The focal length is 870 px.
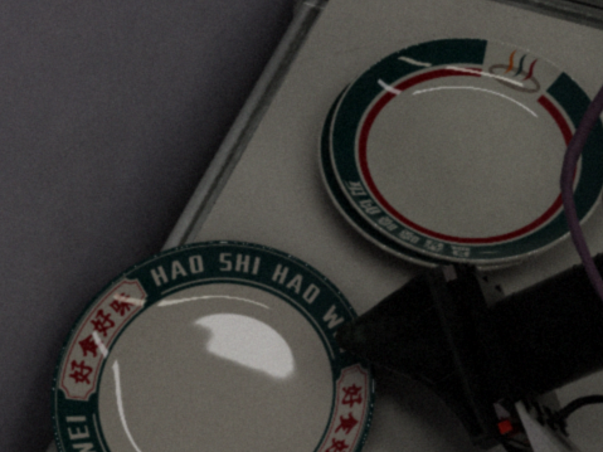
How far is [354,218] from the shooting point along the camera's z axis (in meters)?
0.60

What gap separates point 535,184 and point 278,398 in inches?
9.57

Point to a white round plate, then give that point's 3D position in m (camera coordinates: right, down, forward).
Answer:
(408, 120), at (0.082, -0.081, 0.664)

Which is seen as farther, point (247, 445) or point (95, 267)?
point (95, 267)

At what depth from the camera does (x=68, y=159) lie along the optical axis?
515 millimetres

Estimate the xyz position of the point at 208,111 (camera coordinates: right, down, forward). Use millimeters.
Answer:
(-76, -94, 706)

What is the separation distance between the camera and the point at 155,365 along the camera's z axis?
0.57m

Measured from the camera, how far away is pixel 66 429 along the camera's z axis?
0.53 meters

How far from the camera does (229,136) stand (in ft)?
2.24

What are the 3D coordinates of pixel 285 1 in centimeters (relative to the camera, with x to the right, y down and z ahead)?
(-1.5, -20.9, 80.1)

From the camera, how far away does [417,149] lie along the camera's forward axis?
65.0 cm

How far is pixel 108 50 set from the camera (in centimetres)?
51.7

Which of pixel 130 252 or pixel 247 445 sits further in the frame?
pixel 130 252

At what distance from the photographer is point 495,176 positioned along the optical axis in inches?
24.95

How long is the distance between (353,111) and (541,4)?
0.23m

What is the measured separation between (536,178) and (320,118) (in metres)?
0.17

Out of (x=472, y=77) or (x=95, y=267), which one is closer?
(x=95, y=267)

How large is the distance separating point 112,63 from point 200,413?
0.23 meters
